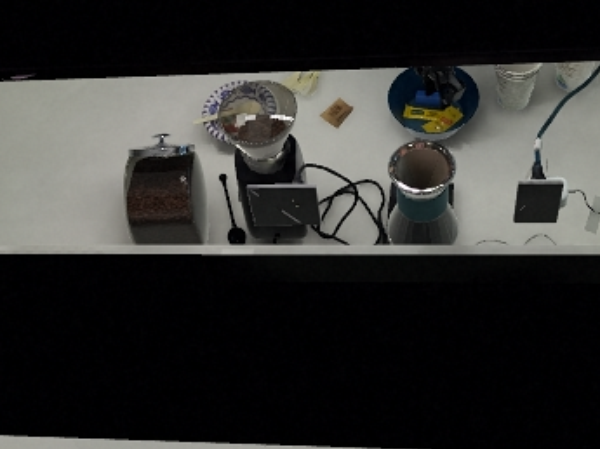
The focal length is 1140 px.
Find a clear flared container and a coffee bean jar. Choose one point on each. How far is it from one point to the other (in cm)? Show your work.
Clear flared container: at (256, 115), depth ≈ 193.6 cm
Coffee bean jar: at (159, 204), depth ≈ 208.5 cm
Gap in the image plane ≈ 22.5 cm
Depth gap = 208.5 - 193.6 = 14.9 cm
Straight-line distance = √(gap in the image plane² + depth gap²) = √(22.5² + 14.9²) = 27.0 cm
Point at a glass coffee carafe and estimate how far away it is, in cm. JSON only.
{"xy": [430, 214], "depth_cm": 199.2}
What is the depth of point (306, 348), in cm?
239.7
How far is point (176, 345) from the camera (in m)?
2.449
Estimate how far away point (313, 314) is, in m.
2.260
